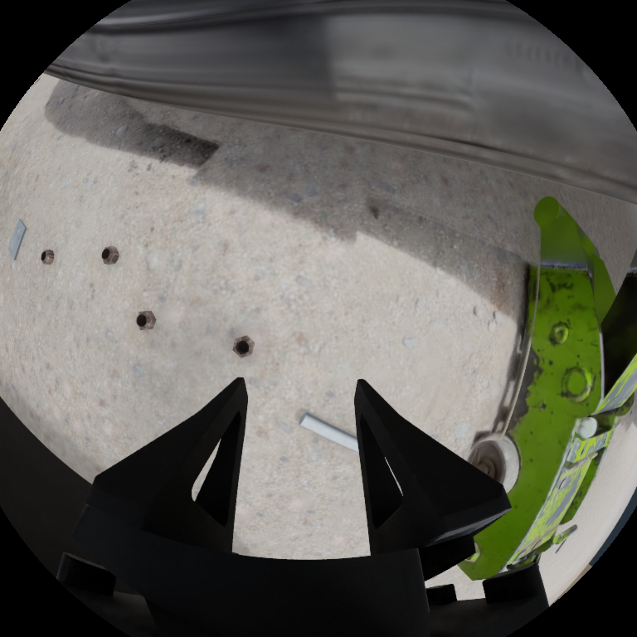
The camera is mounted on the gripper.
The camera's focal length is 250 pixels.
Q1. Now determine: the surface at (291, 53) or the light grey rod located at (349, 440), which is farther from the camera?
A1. light grey rod located at (349, 440)

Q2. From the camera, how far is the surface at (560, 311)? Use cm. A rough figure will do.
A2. 25

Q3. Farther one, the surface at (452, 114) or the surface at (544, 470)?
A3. surface at (544, 470)

